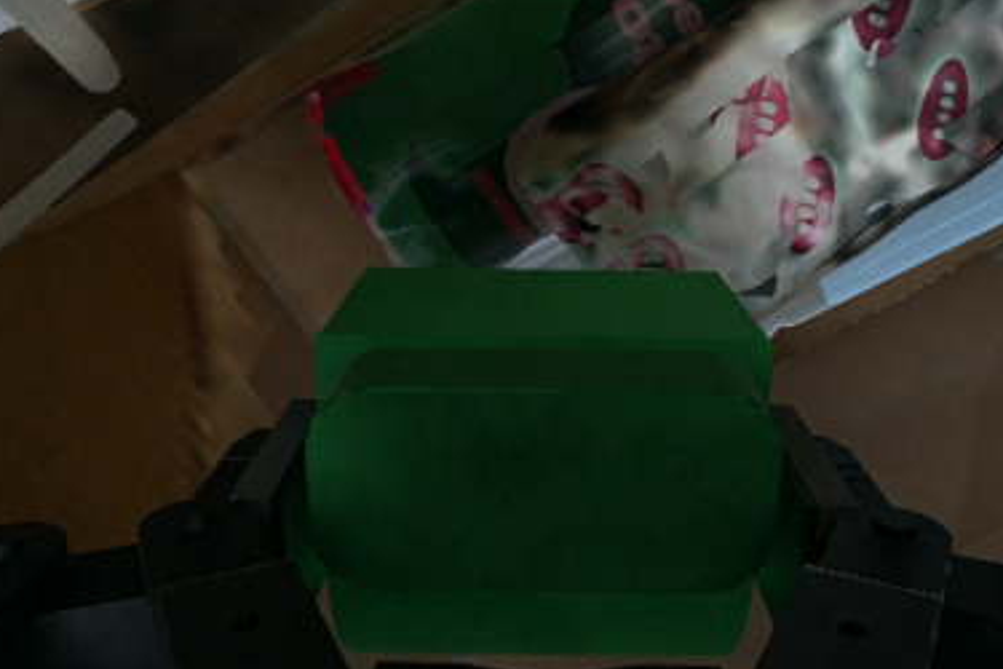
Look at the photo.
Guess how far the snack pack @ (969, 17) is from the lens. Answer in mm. About 212 mm.
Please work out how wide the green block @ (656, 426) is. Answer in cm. Roughly 5.8 cm.
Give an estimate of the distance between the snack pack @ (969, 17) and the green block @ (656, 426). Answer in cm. Best guess: 14.4 cm.
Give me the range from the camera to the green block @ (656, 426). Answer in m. The depth is 0.120 m.
